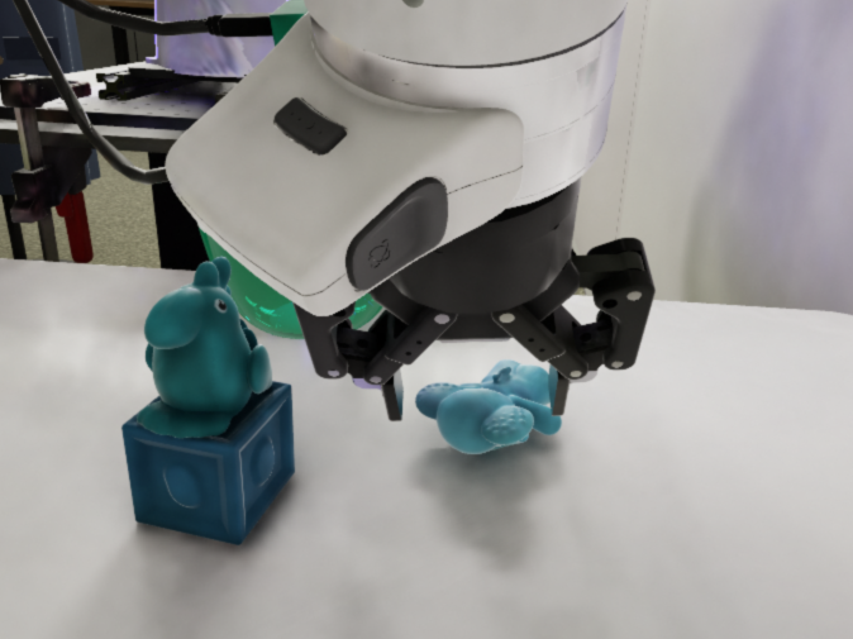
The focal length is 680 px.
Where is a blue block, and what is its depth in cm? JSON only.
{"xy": [236, 478], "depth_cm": 29.4}
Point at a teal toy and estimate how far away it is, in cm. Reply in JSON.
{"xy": [218, 373], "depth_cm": 29.3}
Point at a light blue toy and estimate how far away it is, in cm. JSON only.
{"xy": [465, 420], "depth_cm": 35.6}
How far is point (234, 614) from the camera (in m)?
0.274
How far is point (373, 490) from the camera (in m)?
0.347
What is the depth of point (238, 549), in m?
0.306
